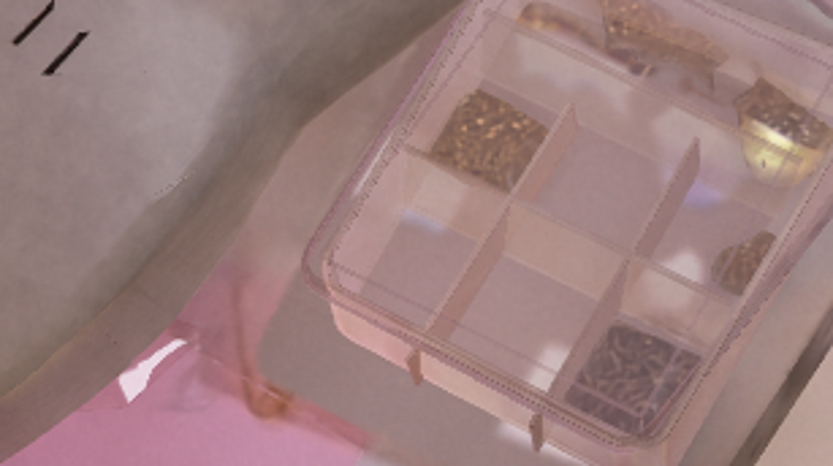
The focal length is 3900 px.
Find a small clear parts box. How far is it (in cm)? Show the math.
Location: (500, 256)
Endpoints: (436, 43), (789, 278)
Span in the image = √((789 - 436)² + (278 - 43)²) = 424 px
Actual span ≈ 12.5 cm
Distance from the camera = focal length × actual span / span in the image = 3900 × 12.5 / 424 = 115.0 cm
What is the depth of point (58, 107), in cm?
77.6
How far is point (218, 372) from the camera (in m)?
1.096
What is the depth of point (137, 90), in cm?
77.8
